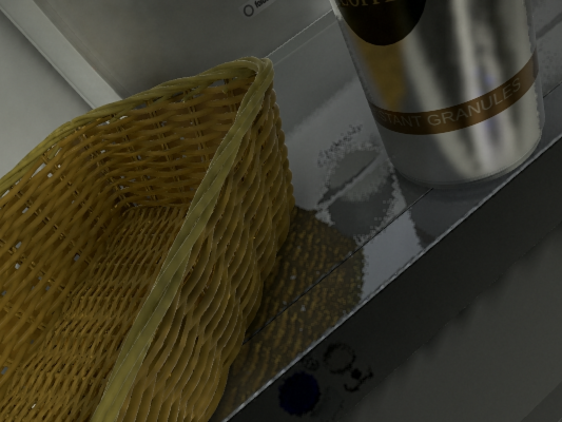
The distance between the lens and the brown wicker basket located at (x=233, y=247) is 19.0 centimeters.
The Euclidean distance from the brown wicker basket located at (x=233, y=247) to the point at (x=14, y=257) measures 13.7 centimeters.
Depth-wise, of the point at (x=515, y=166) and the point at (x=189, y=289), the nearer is the point at (x=189, y=289).
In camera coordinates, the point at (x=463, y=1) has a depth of 16.4 centimeters.
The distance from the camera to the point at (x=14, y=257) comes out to 26.0 centimeters.
